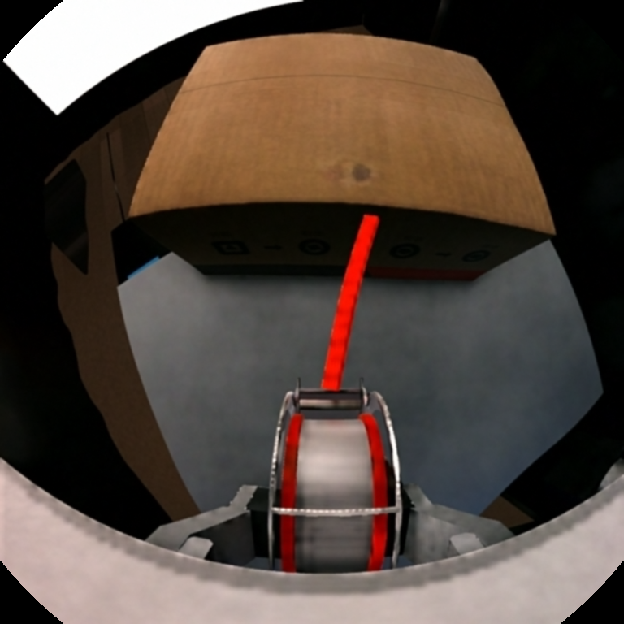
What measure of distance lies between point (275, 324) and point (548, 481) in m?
0.54

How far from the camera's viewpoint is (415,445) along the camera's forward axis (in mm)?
229

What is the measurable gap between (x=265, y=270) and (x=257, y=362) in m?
0.08

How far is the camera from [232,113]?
14.9 cm

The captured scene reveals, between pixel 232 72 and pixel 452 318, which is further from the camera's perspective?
pixel 452 318

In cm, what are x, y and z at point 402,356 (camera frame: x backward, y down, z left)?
(-24.3, 4.1, -8.4)

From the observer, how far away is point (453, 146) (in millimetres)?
139

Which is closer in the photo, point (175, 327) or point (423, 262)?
point (423, 262)

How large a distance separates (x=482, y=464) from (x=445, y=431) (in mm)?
67

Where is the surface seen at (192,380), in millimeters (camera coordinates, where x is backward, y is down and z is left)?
(-247, 67, 117)

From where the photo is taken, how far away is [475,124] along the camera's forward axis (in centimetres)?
14.3

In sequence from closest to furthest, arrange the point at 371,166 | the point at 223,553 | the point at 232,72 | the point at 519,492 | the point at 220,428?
the point at 223,553, the point at 371,166, the point at 232,72, the point at 220,428, the point at 519,492

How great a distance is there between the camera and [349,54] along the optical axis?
15.9cm

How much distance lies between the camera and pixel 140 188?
140 mm

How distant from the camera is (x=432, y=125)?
0.466ft

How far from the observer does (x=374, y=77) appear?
0.15 metres

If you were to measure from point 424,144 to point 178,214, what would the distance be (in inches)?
6.16
